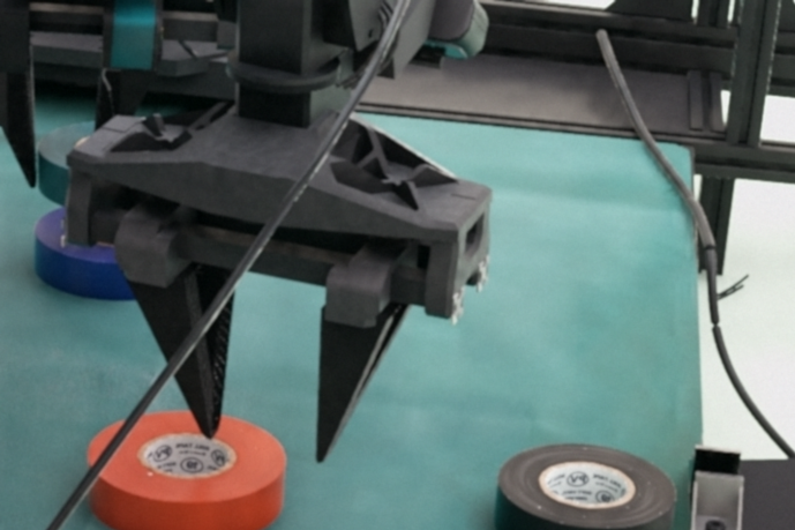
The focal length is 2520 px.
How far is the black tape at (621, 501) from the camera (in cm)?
97.7
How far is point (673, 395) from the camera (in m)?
1.11
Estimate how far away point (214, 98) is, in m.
1.40
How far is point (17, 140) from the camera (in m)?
1.12
